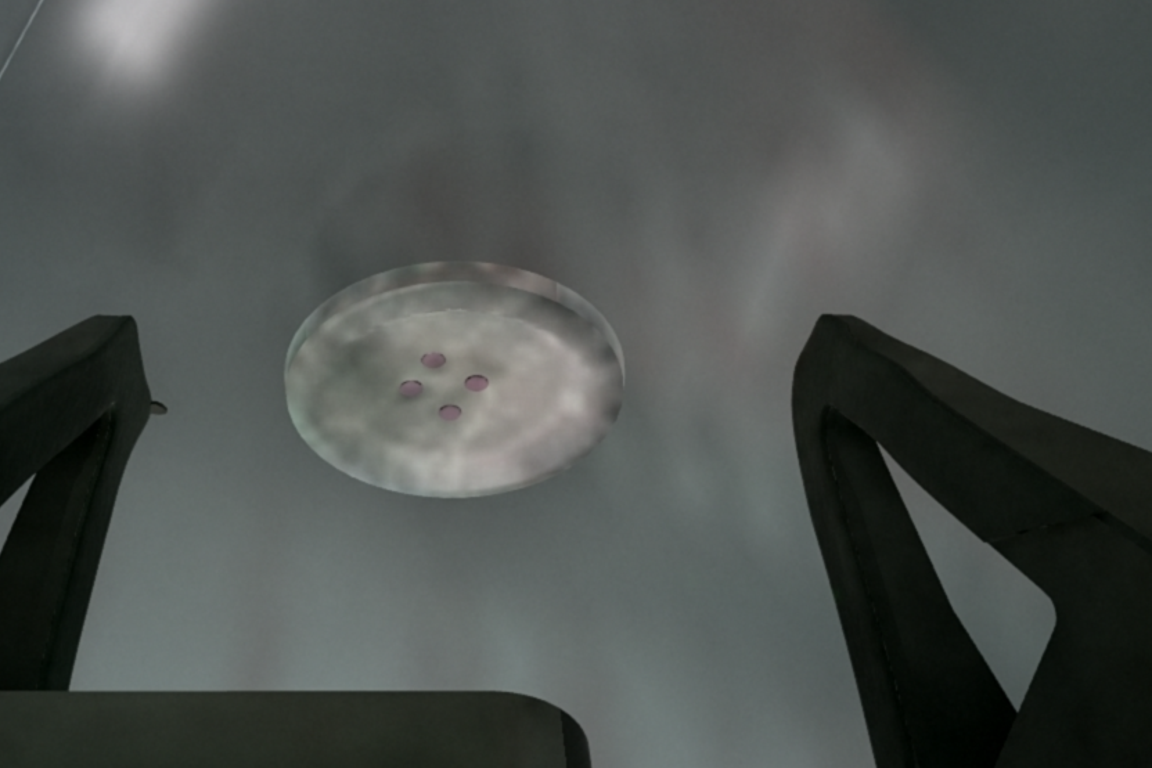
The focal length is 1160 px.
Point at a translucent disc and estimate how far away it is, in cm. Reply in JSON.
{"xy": [461, 342], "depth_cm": 14.9}
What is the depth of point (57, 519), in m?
0.13
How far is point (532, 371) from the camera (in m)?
0.15
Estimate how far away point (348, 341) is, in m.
0.15
